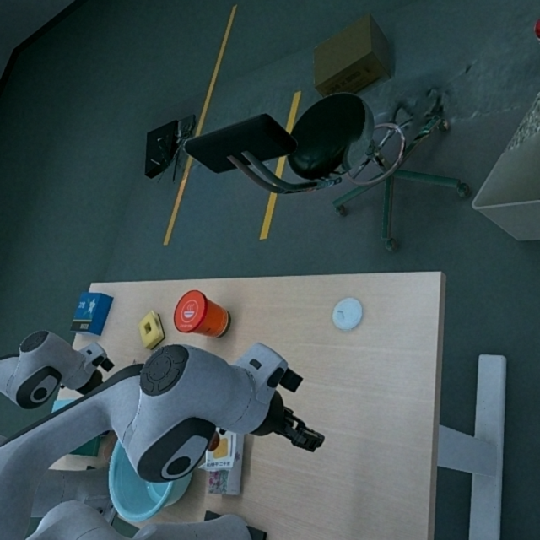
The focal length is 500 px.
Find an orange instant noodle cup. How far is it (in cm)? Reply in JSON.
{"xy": [220, 316], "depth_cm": 125.6}
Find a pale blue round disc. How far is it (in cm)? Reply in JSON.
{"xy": [349, 309], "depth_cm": 107.1}
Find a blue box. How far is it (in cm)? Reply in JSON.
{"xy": [94, 306], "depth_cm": 164.4}
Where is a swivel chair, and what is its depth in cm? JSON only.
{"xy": [342, 132], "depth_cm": 151.6}
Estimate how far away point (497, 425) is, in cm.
142.5
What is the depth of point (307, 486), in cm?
98.6
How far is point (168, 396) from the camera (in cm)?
58.7
